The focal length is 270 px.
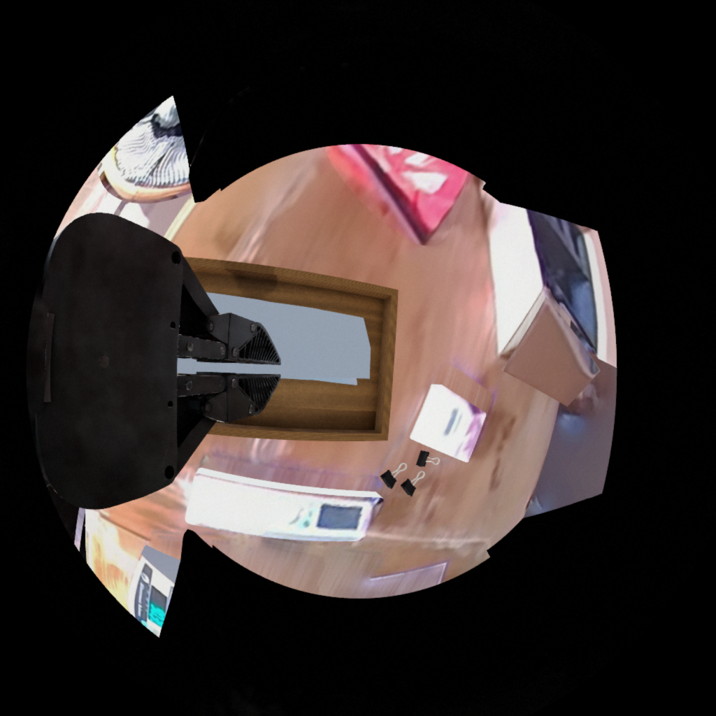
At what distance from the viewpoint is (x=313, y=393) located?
0.873ft

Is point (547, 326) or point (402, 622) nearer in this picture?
point (402, 622)

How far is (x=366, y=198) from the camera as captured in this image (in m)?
0.302

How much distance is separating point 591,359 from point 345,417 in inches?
16.25

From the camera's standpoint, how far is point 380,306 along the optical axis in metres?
0.296

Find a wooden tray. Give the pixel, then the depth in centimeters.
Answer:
(384,369), 28.2 centimeters

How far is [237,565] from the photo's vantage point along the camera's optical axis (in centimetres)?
1.2

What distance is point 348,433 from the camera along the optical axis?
26.0 centimetres

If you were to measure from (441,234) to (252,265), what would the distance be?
255 mm

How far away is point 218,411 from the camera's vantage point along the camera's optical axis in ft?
0.383

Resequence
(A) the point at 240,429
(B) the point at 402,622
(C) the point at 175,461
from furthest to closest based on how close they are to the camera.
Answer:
(A) the point at 240,429, (C) the point at 175,461, (B) the point at 402,622

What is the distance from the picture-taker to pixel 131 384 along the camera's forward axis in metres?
0.054

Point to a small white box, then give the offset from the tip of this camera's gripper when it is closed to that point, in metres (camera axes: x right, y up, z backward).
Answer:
(442, 424), offset (0.170, -0.070, -0.114)

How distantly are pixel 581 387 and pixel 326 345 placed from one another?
42.1cm

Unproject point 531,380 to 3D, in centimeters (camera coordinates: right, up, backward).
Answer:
(26.6, -3.4, -36.0)

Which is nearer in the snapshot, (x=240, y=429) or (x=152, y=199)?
(x=240, y=429)

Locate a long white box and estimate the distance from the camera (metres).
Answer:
[335, 514], 0.257 metres

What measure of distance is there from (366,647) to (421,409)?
0.319 metres

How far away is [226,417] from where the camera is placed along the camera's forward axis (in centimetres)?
12.3

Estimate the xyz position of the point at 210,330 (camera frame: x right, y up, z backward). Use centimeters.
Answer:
(-6.7, 1.2, -11.0)
